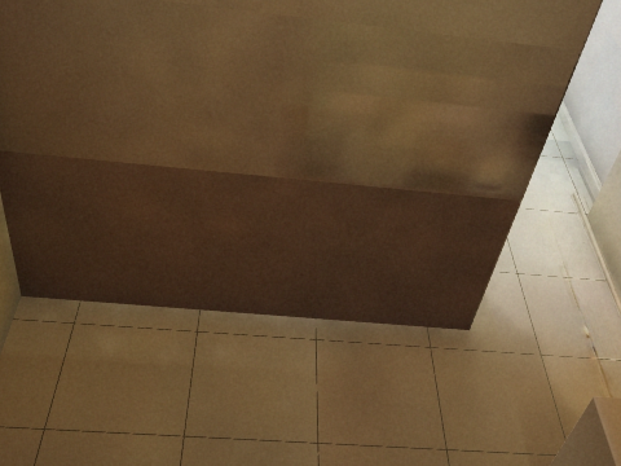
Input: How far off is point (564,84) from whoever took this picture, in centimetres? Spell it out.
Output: two hundred twenty centimetres
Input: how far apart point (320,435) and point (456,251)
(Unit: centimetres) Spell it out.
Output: seventy-nine centimetres
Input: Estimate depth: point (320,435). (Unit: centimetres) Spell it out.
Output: two hundred fifty-four centimetres
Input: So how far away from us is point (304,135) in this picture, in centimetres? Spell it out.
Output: two hundred thirty-three centimetres
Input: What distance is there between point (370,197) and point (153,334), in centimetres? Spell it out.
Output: ninety-four centimetres
